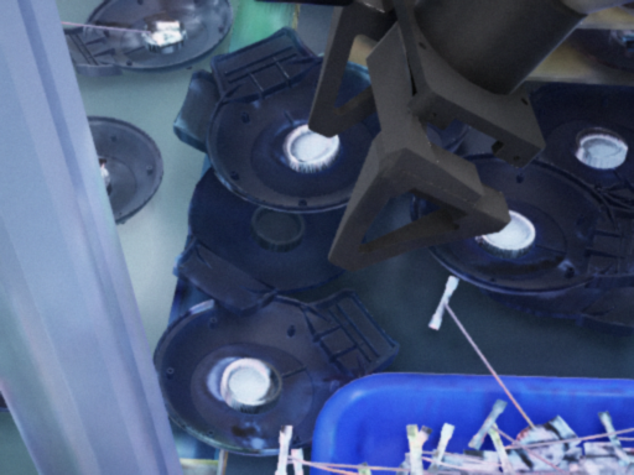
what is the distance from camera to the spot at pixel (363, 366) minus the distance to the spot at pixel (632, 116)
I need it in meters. -0.136 m.
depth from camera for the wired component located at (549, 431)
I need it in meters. 0.590 m.
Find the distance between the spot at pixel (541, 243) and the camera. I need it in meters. 0.666 m.
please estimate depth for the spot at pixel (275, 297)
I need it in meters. 0.658 m.
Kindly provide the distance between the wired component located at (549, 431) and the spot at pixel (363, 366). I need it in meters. 0.107 m.
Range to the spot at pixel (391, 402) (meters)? 0.605 m.
